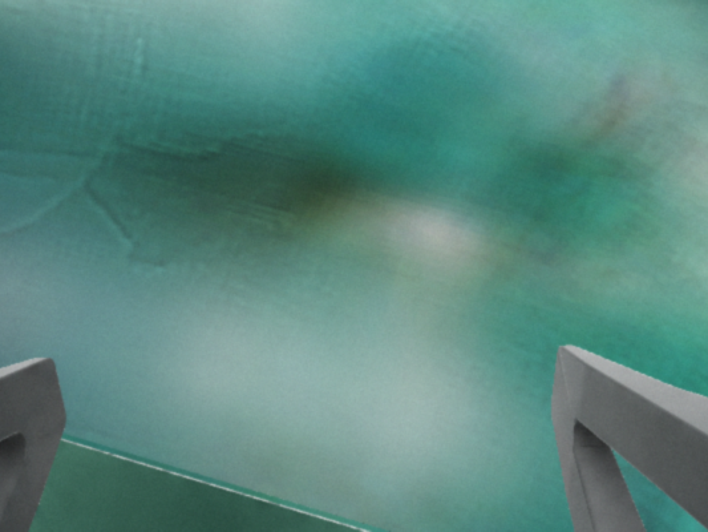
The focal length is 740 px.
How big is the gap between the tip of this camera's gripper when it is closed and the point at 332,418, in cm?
15.3

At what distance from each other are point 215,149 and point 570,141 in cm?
15.7

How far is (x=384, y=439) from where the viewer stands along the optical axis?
27.8 cm

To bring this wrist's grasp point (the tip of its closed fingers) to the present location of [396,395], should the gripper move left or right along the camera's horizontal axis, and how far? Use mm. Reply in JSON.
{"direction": "right", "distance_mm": 25}

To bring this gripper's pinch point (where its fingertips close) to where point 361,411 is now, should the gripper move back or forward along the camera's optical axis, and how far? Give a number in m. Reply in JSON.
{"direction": "forward", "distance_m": 0.149}

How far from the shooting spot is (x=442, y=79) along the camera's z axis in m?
0.34

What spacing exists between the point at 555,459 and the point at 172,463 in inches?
5.66

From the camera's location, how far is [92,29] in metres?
0.35

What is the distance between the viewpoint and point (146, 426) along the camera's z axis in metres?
0.28

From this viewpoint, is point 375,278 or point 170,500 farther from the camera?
point 170,500

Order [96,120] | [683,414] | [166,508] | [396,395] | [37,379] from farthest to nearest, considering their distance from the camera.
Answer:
[166,508], [96,120], [396,395], [37,379], [683,414]

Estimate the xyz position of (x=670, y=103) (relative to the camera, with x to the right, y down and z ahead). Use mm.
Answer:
(143, -74, 328)

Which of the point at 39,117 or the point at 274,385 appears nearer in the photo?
the point at 274,385

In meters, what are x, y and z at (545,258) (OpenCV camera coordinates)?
(0.079, -0.003, 0.303)

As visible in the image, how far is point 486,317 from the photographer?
0.29m

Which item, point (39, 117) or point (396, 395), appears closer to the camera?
point (396, 395)

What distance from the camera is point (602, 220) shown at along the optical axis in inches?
12.14

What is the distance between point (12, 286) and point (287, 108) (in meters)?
0.14

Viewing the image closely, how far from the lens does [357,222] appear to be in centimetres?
31.1

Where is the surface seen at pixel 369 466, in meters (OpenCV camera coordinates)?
(0.006, 0.075, 0.275)

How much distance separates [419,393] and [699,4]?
23.3 cm

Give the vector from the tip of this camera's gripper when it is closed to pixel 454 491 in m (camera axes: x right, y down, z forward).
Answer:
(0.046, 0.062, 0.137)

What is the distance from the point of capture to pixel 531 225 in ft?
1.01

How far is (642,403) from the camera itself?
8.9 centimetres

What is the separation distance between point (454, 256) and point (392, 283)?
2.9 centimetres

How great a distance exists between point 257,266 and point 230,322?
26 millimetres

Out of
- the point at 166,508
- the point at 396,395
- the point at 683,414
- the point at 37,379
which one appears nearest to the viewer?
the point at 683,414
